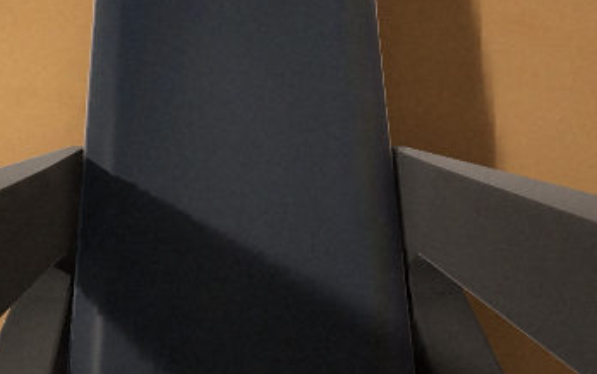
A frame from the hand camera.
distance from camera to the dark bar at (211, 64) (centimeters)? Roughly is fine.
6
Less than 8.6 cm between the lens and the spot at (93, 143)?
yes
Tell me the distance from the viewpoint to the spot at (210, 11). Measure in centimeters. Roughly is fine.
6
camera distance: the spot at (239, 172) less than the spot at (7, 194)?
no
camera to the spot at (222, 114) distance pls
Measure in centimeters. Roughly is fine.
6
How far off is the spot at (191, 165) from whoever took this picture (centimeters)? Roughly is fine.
6
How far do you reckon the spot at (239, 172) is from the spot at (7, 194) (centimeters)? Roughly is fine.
3
